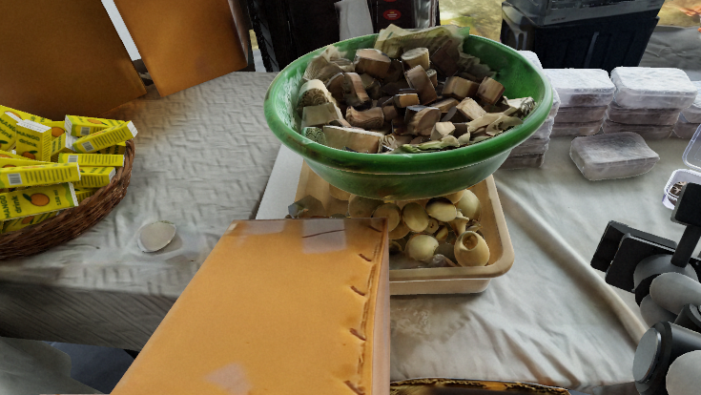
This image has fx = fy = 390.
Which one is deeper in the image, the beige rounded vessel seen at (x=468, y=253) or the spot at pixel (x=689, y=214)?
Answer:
the beige rounded vessel seen at (x=468, y=253)
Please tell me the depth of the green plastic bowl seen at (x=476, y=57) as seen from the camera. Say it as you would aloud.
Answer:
seventy-one centimetres
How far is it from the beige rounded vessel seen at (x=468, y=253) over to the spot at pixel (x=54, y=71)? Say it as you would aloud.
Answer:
one hundred nineteen centimetres
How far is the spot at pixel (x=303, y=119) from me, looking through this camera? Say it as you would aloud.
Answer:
sixty-four centimetres
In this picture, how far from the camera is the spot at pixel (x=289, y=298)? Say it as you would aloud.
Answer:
thirty-seven centimetres
